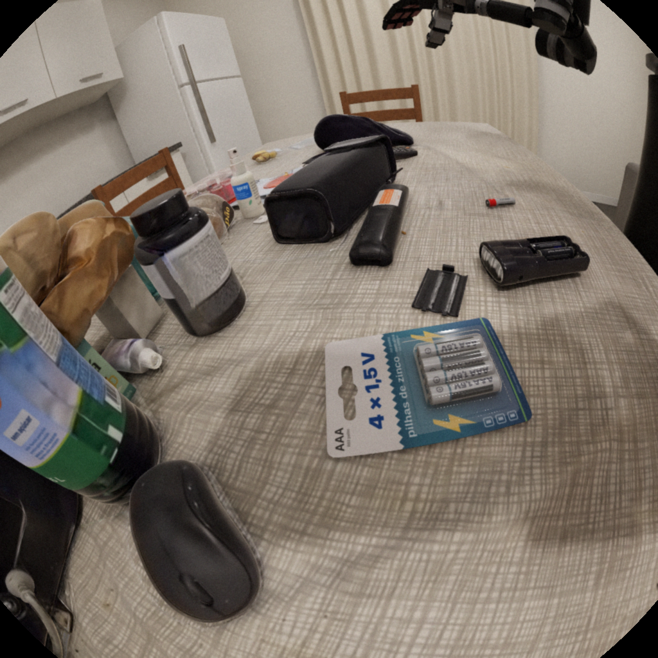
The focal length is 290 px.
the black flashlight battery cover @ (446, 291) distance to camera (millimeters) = 222
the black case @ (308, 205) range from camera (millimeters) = 287
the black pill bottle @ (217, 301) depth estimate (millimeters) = 230
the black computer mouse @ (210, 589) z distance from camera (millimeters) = 90
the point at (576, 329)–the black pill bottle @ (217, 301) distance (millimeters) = 289
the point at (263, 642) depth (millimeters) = 82
